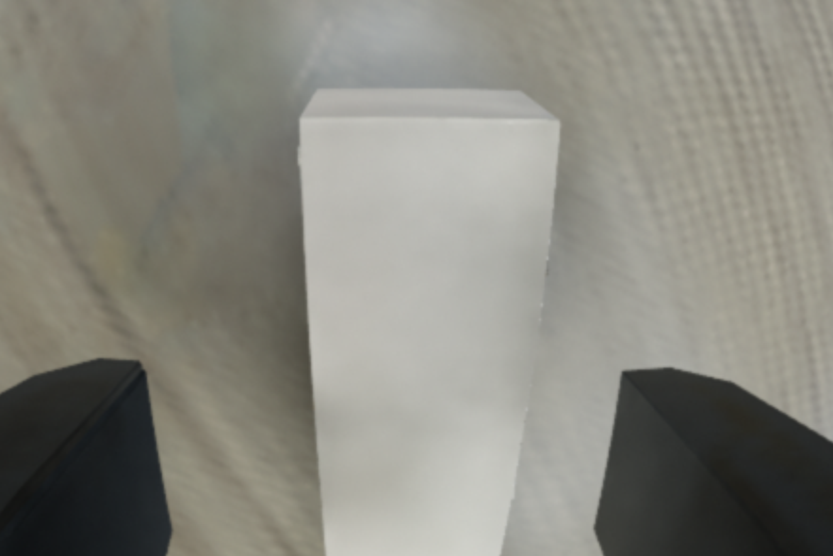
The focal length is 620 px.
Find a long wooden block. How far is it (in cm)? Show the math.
Location: (424, 330)
Endpoints: (311, 356), (534, 356)
Apparent span = 534 - 311 = 223 px
Real span ≈ 2.8 cm
Distance = focal length · real span / apparent span = 620 · 2.8 / 223 = 7.8 cm
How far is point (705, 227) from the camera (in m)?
0.117
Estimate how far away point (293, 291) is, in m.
0.120
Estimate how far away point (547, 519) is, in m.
0.130
